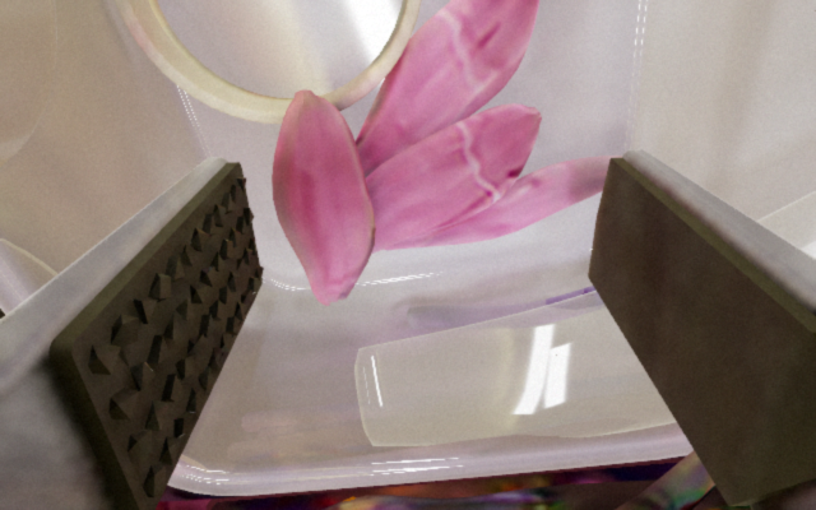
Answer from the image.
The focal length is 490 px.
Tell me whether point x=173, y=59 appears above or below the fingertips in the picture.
above
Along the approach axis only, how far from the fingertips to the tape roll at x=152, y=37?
0.5 inches
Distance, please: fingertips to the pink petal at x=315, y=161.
0.9 inches
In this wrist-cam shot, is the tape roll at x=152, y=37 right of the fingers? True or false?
false
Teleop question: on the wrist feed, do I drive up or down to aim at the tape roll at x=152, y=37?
up
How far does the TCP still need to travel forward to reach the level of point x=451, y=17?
0.8 inches
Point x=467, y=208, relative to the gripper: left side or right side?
right
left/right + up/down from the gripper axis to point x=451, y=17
0.2 inches right; 1.3 inches up
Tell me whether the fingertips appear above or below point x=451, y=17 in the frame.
below
